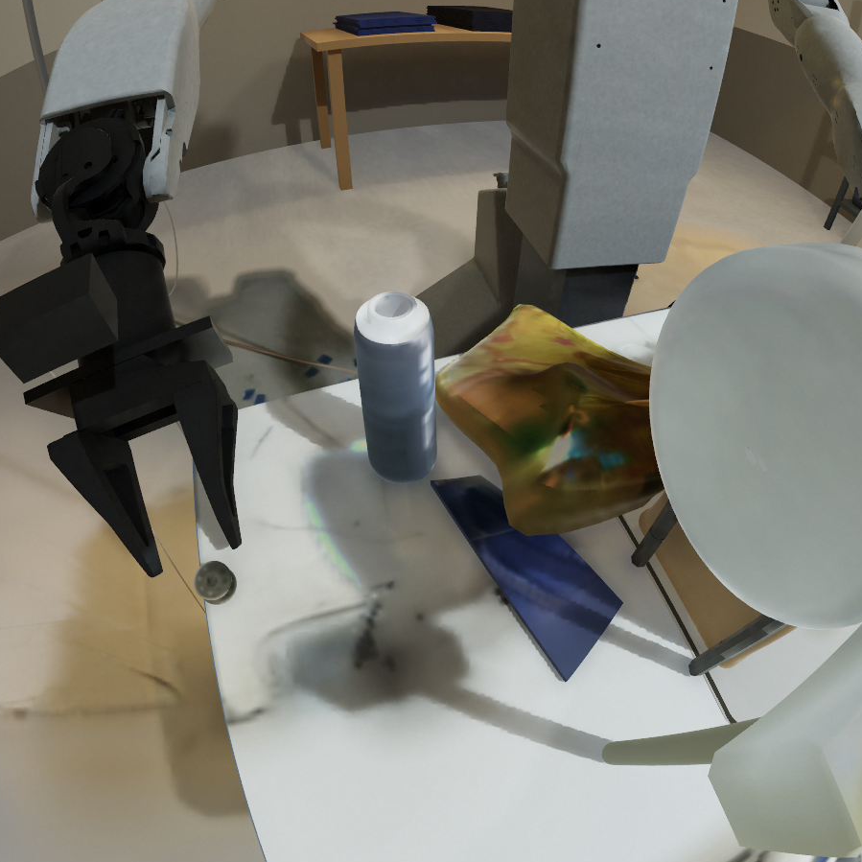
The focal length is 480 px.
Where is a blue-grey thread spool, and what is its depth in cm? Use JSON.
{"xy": [402, 361], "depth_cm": 19.8}
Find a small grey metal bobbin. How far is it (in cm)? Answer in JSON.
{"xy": [213, 575], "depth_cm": 22.2}
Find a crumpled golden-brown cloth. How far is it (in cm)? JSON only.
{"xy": [517, 389], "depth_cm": 27.3}
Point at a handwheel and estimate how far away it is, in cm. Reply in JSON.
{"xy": [776, 495], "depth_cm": 8.5}
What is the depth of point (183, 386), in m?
0.187
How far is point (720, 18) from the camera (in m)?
0.300
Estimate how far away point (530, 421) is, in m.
0.257
